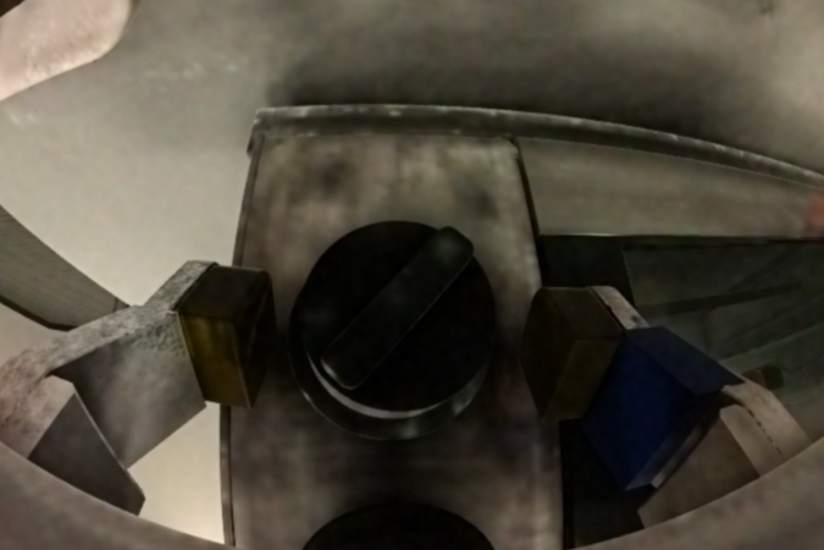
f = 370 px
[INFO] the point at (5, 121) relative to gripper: left by 6.5 in, up by 1.9 in, forward by 1.8 in
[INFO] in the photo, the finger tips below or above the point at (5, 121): below
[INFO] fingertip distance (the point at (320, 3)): 3.0 in
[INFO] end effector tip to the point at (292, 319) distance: 1.0 in
